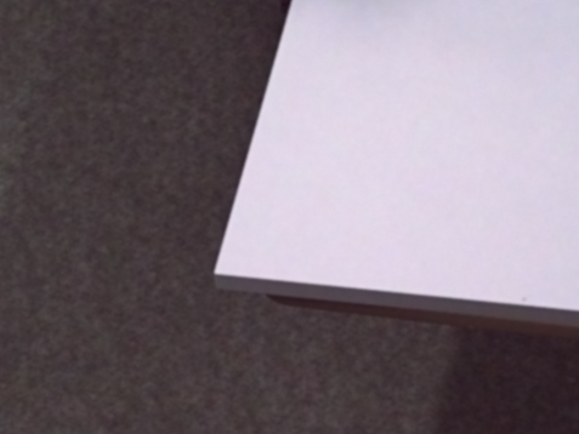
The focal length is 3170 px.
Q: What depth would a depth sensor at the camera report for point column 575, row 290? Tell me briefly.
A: Somewhere near 2.51 m.
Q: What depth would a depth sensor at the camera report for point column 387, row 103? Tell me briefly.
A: Somewhere near 2.65 m.
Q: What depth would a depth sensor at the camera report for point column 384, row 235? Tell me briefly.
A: Somewhere near 2.56 m.
